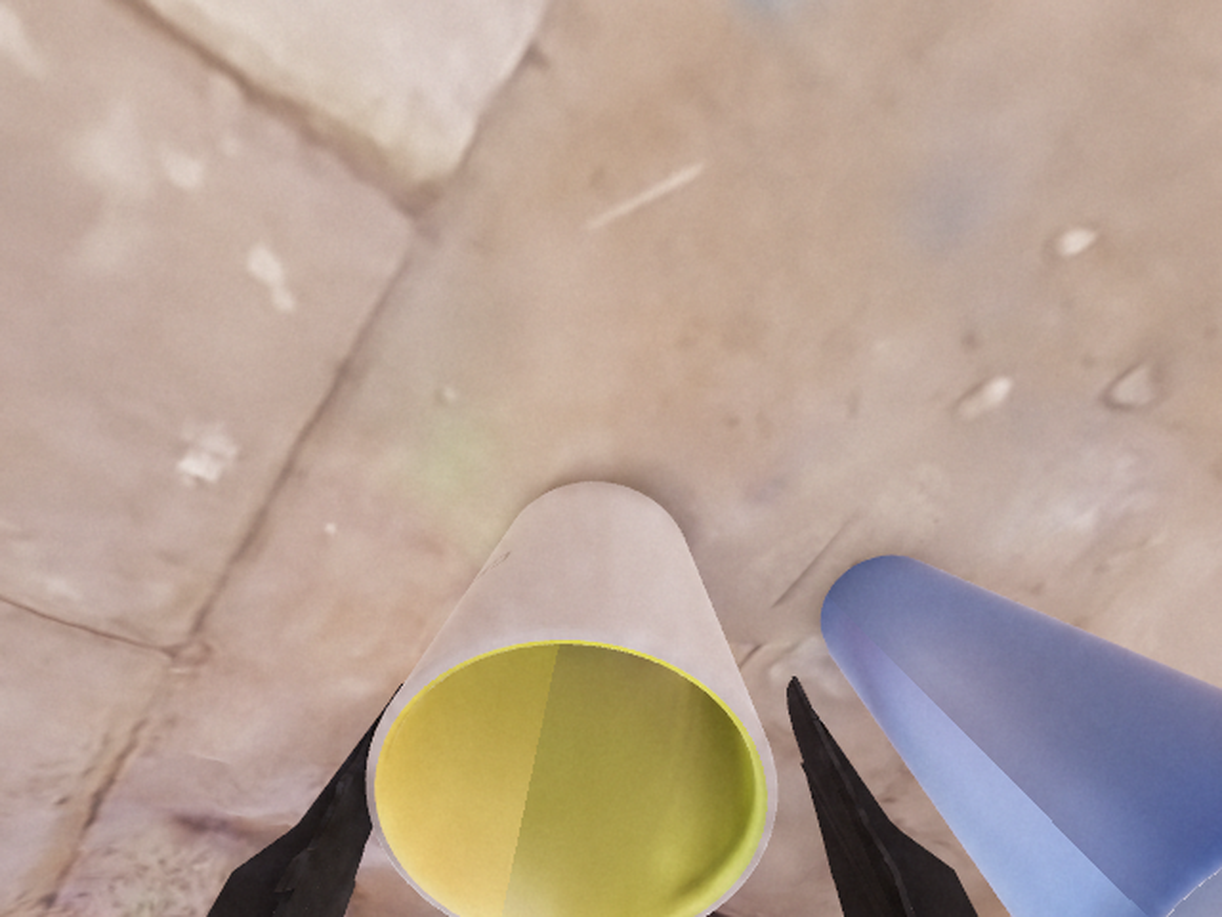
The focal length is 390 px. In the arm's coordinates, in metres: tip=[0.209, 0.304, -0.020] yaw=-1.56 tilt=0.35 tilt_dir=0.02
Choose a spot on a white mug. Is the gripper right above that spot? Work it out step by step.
White mug: at (606, 694)
Going straight down, the gripper lands at: (603, 551)
Gap right in the image ≈ 0.001 m
Gap up in the image ≈ -0.049 m
Image right, in the arm's axes = (cos(yaw), sin(yaw)) = (cos(-1.56), sin(-1.56)) = (0.011, -1.000)
Image up, in the arm's axes = (-sin(yaw), cos(yaw)) = (1.000, 0.011)
Move = gap right × image right + gap up × image up = 0.001 × (0.011, -1.000) + (-0.049) × (1.000, 0.011) = (-0.049, -0.002) m
New position = tip + move = (0.209, 0.304) + (-0.049, -0.002) = (0.160, 0.302) m
Distance to move = √((-0.049)² + (-0.002)²) = 0.049 m
Lined up (within 0.02 m)? 0.049 ≥ 0.02, so no
